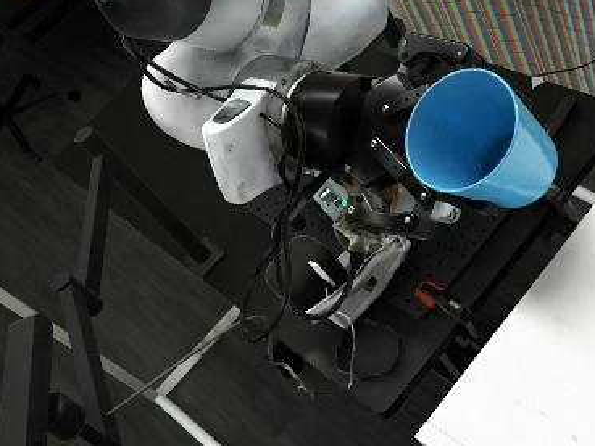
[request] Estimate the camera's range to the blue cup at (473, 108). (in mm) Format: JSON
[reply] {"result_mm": 540}
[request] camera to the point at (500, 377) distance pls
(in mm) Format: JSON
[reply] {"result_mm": 514}
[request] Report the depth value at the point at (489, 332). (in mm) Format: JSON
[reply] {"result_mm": 2167}
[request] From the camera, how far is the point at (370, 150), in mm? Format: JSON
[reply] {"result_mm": 577}
